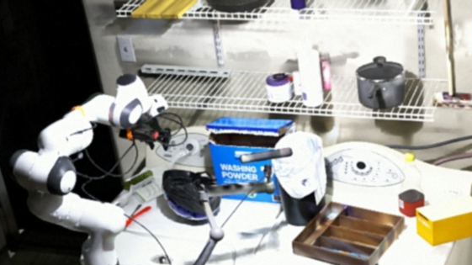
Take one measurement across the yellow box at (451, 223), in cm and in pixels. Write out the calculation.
True span ≈ 14.5 cm
Edge pixels: (446, 201), (456, 240)
Span in pixels = √((456 − 446)² + (240 − 201)²) = 40 px
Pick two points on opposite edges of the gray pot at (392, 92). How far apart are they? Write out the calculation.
True span ≈ 17.5 cm
Edge pixels: (358, 94), (405, 90)
Span in pixels = √((405 − 358)² + (94 − 90)²) = 47 px
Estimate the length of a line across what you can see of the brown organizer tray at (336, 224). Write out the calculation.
True span ≈ 32.1 cm
Edge pixels: (307, 224), (391, 245)
Span in pixels = √((391 − 307)² + (245 − 224)²) = 87 px
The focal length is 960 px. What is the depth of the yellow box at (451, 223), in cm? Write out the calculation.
Distance = focal length × true span / span in pixels = 960 × 14.5 / 40 = 348.0 cm
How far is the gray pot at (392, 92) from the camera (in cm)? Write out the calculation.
Distance = focal length × true span / span in pixels = 960 × 17.5 / 47 = 357.4 cm
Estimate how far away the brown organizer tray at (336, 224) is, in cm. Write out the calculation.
Distance = focal length × true span / span in pixels = 960 × 32.1 / 87 = 354.2 cm
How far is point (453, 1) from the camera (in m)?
3.609
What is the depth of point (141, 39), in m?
4.081
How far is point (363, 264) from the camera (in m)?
3.285
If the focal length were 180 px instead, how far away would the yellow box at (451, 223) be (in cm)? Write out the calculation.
Distance = focal length × true span / span in pixels = 180 × 14.5 / 40 = 65.2 cm
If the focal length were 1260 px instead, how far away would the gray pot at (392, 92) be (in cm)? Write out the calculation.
Distance = focal length × true span / span in pixels = 1260 × 17.5 / 47 = 469.1 cm
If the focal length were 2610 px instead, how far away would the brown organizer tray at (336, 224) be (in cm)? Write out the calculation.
Distance = focal length × true span / span in pixels = 2610 × 32.1 / 87 = 963.0 cm
